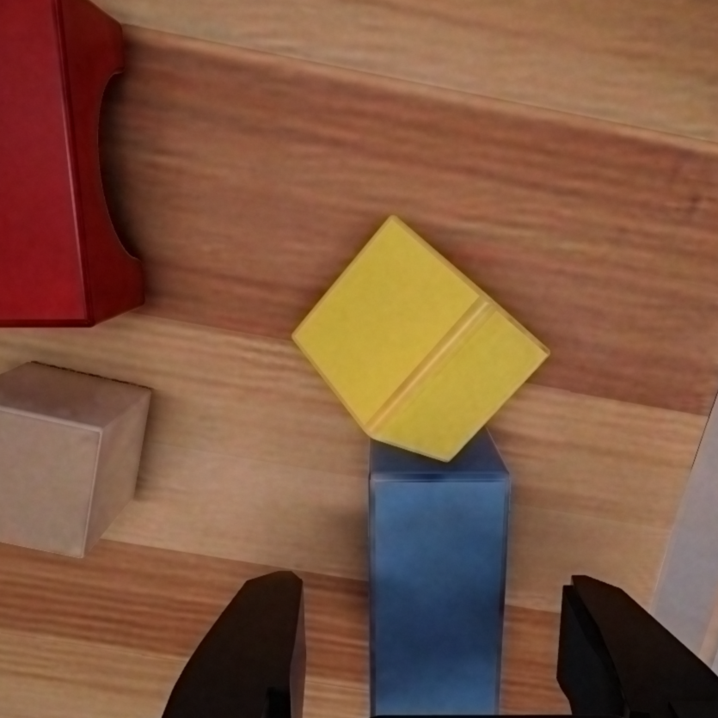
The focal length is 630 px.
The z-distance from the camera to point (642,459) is 6 inches.
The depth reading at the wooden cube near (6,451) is 5 inches.
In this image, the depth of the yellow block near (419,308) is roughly 4 inches.
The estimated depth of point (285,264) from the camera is 6 inches.
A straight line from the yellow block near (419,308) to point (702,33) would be 4 inches long.
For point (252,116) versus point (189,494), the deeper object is point (189,494).
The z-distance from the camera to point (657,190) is 5 inches.
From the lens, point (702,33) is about 5 inches away.
